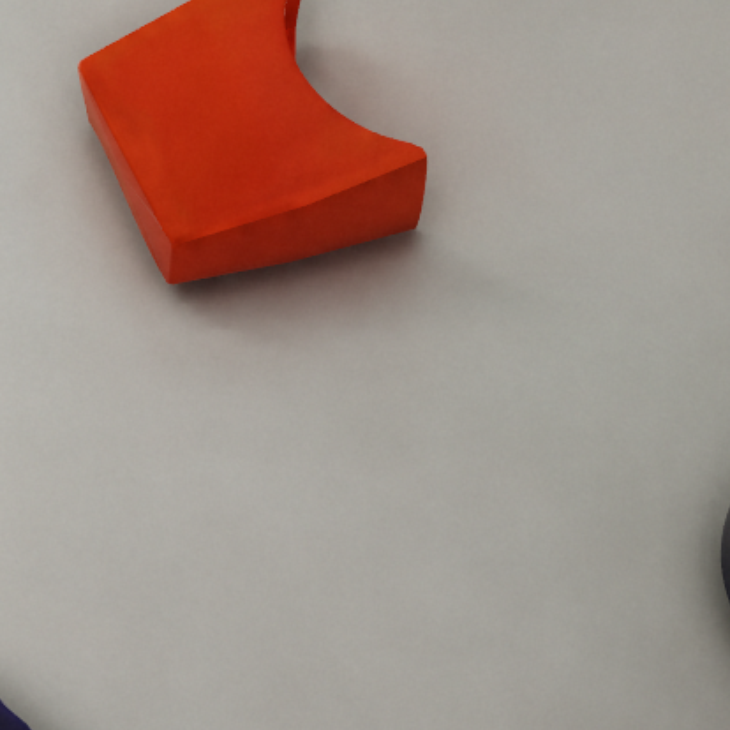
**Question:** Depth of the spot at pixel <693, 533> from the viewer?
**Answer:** Approximately 0.508 m.

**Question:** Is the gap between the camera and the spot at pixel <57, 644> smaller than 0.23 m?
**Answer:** No.

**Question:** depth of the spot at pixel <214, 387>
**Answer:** 0.518 m or so.

